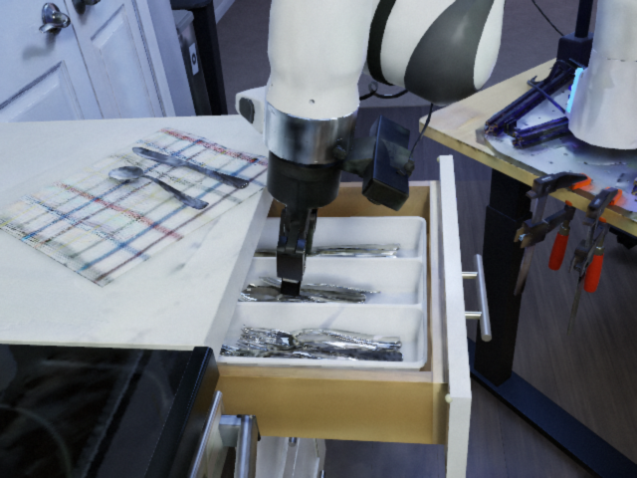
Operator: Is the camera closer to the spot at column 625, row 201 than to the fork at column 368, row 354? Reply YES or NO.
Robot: NO
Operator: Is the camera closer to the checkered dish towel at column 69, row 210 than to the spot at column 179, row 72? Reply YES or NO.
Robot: YES
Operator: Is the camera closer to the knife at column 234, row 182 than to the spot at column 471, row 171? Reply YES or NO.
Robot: YES
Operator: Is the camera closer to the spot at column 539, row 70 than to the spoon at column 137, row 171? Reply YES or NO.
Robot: NO
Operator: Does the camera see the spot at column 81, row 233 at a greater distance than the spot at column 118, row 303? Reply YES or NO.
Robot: YES
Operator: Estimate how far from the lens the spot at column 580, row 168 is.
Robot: Around 41.4 inches
